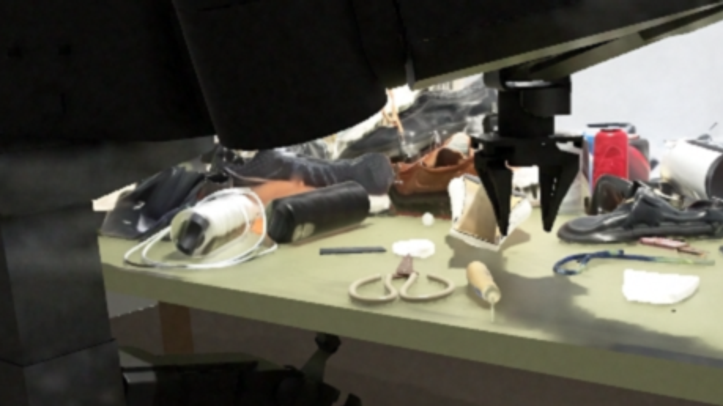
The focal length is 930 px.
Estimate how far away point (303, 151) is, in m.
1.595
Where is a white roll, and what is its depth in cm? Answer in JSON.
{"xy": [701, 172], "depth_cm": 122.3}
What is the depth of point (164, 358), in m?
1.138
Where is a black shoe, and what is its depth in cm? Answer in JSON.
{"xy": [608, 230], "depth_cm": 115.2}
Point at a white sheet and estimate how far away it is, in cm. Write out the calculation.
Pixel: (643, 287)
Endpoints: (624, 284), (692, 291)
Size in the image = √((692 - 624)² + (291 - 284)²) = 68 px
True size ≈ 6.6 cm
Distance from the camera = focal length × true size / size in the image = 930 × 6.6 / 68 = 90.3 cm
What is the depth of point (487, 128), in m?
1.021
